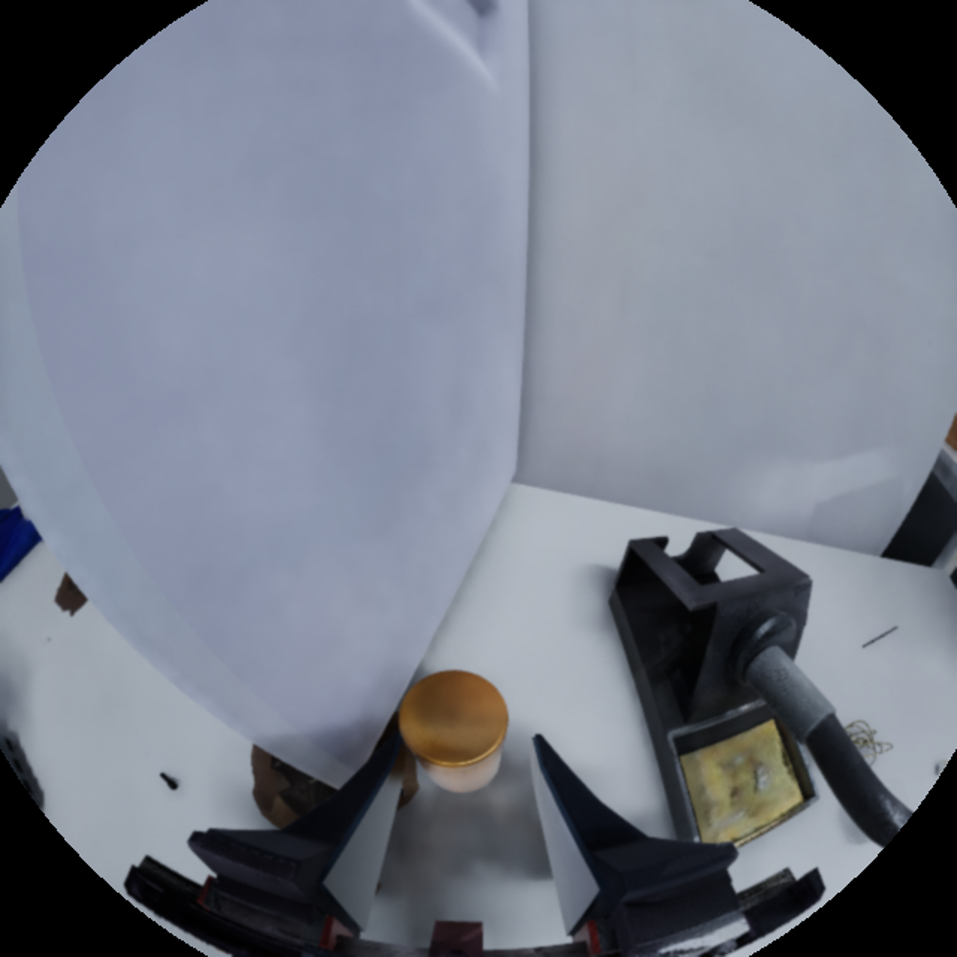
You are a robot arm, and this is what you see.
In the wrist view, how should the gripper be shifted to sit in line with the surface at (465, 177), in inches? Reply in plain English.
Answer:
For a straight-on approach to the surface at (465, 177), shift the end effector 0.0 inches to the left and 7.8 inches up.
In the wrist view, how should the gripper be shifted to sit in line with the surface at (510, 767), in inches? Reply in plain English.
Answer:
For a straight-on approach to the surface at (510, 767), shift the end effector 0.7 inches to the right and 1.3 inches down.
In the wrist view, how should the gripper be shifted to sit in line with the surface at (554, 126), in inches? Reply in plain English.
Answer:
For a straight-on approach to the surface at (554, 126), shift the end effector 1.9 inches to the right and 11.5 inches up.
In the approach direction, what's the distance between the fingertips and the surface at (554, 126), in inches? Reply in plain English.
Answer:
Moving straight along its axis, the tool tip reaches the level of the surface at (554, 126) after 3.0 inches.
